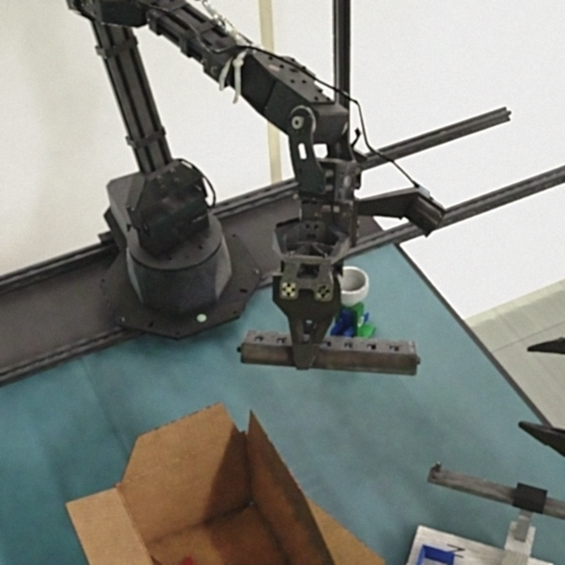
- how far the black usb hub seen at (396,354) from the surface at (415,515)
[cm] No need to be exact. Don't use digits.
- twenty-seven centimetres
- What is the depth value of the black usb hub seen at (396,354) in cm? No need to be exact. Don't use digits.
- eighty-eight centimetres
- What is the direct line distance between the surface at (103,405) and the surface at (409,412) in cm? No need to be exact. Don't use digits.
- thirty-seven centimetres
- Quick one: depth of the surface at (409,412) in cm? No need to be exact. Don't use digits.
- one hundred seventeen centimetres
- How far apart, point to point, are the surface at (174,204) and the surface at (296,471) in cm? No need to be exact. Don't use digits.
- thirty-six centimetres
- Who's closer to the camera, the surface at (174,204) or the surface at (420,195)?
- the surface at (420,195)
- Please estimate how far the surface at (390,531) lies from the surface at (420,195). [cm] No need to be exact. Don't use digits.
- forty-one centimetres
